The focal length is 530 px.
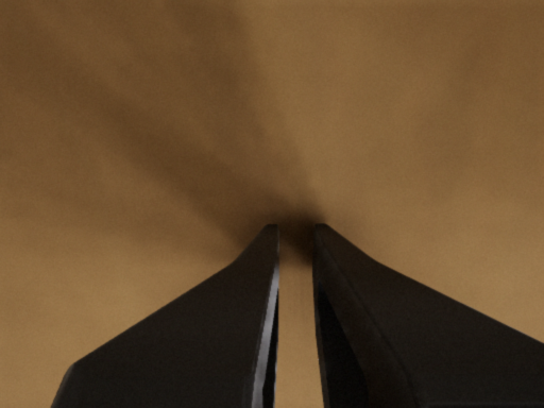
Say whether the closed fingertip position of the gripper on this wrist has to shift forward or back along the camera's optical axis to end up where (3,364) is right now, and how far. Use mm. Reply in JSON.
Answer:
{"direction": "forward", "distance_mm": 21}

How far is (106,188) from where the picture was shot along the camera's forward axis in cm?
12.0

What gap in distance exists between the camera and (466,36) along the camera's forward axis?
102 mm

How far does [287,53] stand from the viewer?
0.341 ft

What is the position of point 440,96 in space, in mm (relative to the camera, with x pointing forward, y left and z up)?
(108, -34, 22)

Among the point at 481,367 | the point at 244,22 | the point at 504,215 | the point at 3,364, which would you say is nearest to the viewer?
the point at 481,367

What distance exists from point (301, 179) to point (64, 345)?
0.082 meters

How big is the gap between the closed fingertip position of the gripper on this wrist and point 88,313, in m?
0.058

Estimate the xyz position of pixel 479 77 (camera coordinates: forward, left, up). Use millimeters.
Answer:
(106, -42, 25)

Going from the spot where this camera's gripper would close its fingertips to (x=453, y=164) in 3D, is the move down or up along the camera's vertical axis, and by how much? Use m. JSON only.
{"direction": "up", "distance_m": 0.019}

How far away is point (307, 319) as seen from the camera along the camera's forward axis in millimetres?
140

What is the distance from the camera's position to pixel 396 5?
99 mm

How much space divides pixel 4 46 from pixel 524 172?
4.39 inches

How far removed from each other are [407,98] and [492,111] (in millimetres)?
18

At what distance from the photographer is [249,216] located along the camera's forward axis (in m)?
0.123

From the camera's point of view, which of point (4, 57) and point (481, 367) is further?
point (4, 57)

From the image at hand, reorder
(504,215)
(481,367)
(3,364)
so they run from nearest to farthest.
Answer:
1. (481,367)
2. (504,215)
3. (3,364)

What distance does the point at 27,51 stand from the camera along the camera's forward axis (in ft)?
0.342

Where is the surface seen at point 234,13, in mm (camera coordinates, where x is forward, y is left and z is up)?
(100, 7, 36)

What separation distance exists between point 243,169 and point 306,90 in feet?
0.073

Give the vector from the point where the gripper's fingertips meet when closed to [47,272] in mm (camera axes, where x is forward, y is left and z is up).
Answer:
(4, 62, -7)

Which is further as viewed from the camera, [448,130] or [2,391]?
[2,391]

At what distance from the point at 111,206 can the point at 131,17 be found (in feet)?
0.142

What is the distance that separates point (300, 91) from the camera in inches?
4.25

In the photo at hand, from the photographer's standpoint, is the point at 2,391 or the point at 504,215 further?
the point at 2,391

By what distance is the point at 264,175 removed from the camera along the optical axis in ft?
0.387
